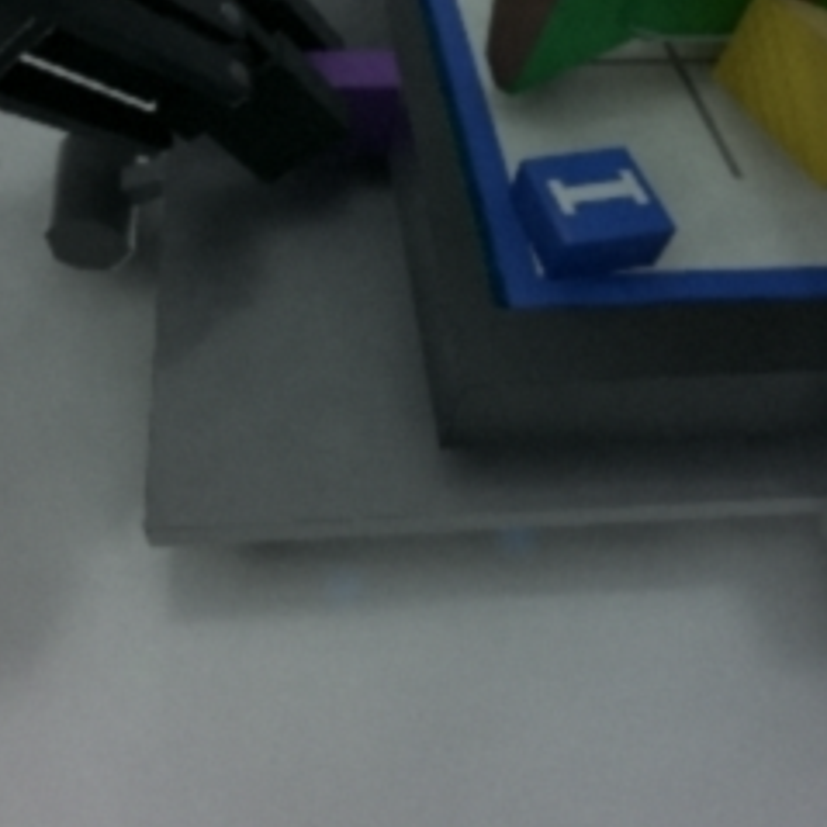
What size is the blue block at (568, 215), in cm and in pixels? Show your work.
Physical span ≈ 1.8 cm
Edge pixels: (519, 223), (660, 201)
Span in pixels = √((660 - 519)² + (223 - 201)²) = 143 px
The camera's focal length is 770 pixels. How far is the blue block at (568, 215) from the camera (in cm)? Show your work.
Distance = focal length · physical span / span in pixels = 770 · 1.8 / 143 = 9.7 cm
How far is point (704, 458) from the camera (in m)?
0.113
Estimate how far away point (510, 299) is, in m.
0.101
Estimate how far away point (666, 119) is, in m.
0.123
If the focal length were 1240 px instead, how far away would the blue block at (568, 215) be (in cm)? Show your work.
Distance = focal length · physical span / span in pixels = 1240 · 1.8 / 143 = 15.6 cm
